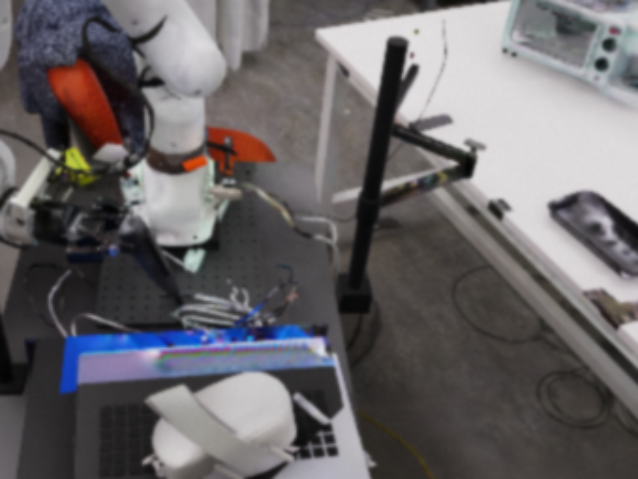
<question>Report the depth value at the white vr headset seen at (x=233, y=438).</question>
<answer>3.2 feet</answer>
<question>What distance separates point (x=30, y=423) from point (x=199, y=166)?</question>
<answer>1.8 feet</answer>
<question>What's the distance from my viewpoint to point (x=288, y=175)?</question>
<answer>5.7 feet</answer>
